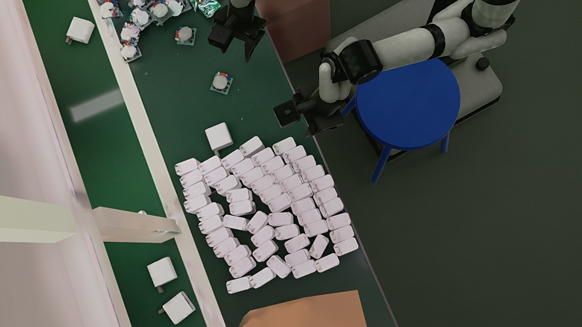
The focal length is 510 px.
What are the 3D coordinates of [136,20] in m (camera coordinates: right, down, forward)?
(-0.378, -0.351, 1.244)

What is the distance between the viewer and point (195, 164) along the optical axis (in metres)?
1.16

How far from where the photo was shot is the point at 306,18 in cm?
171.2

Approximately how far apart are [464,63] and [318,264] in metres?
1.01

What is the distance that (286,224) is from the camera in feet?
3.67

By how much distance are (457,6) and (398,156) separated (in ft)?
3.01

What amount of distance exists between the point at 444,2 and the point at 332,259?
0.80 m

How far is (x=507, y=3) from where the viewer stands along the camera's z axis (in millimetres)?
784

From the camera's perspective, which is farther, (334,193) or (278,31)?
(278,31)

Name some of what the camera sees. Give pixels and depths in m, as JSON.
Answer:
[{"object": "white block", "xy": [246, 166], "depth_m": 1.148}, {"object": "white charger casing", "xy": [288, 143], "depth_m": 1.148}]

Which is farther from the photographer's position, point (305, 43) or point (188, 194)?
point (305, 43)

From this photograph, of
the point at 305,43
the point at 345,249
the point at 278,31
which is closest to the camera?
the point at 345,249

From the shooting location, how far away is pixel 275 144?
45.28 inches

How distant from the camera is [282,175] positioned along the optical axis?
113.6cm

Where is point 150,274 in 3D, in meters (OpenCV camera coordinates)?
(-0.321, 0.253, 1.158)

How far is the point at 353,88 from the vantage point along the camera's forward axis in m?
1.77

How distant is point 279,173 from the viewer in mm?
1138

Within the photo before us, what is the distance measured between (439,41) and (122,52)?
30.07 inches
